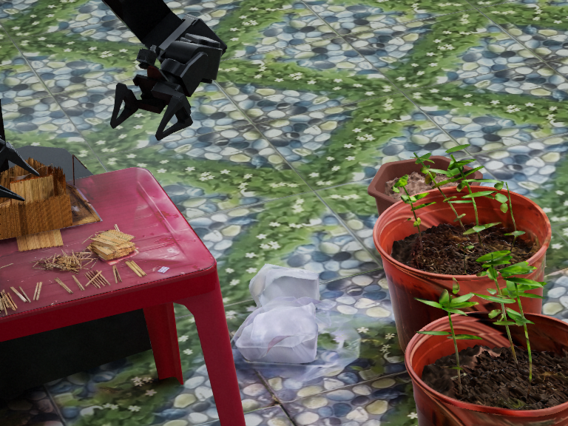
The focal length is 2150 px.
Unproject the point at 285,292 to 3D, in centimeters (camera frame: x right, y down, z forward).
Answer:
(0.4, 16.3, 441.1)

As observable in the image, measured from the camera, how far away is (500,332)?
12.905ft

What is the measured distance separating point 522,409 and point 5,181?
1008 millimetres

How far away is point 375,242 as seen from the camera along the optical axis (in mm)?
4182

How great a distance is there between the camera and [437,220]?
4.369m

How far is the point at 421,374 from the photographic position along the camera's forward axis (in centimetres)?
387.2

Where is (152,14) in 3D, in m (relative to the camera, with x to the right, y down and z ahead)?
(-0.254, -0.385, 4.167)

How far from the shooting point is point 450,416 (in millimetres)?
3694

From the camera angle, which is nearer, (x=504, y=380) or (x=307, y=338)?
(x=504, y=380)

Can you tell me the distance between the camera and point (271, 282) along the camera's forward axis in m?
4.376

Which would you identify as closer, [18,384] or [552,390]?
[552,390]

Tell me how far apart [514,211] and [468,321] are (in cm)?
47.2

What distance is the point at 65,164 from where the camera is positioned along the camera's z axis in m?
4.605

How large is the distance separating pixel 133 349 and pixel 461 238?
69.6 cm

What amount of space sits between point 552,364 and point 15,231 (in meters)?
0.996

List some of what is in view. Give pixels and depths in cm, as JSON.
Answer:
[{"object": "orange-brown plant pot", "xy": [452, 373], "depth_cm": 386.5}, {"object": "white translucent packaging", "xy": [271, 336], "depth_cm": 426.6}, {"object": "light brown wooden panel", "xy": [44, 242], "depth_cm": 376.3}]

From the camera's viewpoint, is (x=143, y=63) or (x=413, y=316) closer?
(x=143, y=63)

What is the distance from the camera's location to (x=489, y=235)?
432.3cm
